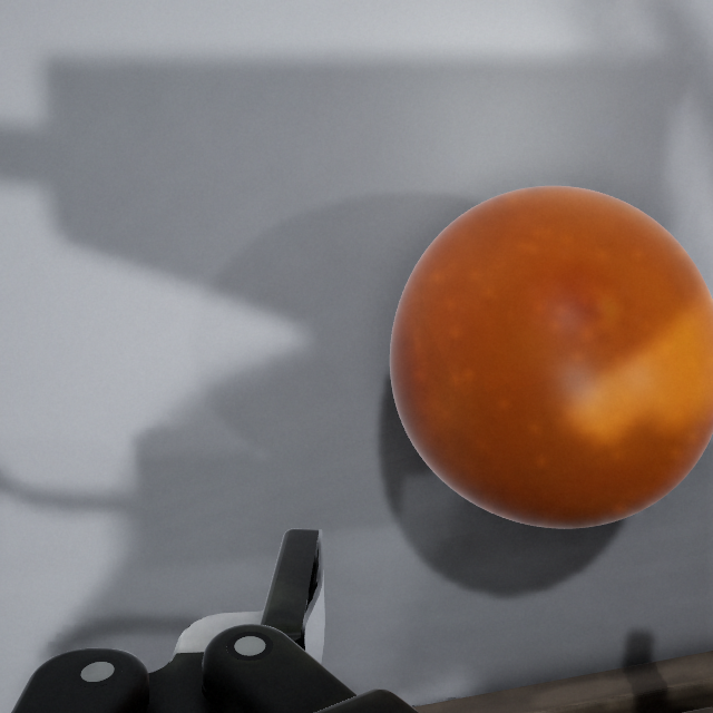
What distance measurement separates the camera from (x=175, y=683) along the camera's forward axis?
0.369ft

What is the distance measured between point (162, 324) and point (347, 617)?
3.77 inches

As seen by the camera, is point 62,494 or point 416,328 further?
point 62,494

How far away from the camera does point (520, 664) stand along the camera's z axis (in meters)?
0.24

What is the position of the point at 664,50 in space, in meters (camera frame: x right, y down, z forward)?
(0.072, -0.072, 0.200)

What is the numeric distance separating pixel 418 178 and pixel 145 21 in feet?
0.25

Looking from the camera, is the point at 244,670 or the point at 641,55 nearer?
the point at 244,670

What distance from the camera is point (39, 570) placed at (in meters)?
0.24

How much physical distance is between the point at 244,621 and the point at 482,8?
0.487 ft

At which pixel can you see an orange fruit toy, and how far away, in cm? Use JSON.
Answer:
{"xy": [514, 337], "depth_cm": 15.2}

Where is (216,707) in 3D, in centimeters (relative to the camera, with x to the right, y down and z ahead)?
(-1.8, 4.5, 10.8)

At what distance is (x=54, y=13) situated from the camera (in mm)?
203

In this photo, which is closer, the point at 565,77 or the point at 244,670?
the point at 244,670

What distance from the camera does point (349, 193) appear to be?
0.689ft

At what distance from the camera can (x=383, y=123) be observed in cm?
20.6

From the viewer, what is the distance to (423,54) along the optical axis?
20.2cm

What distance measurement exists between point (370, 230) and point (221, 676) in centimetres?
13.0

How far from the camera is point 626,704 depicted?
22.5 cm
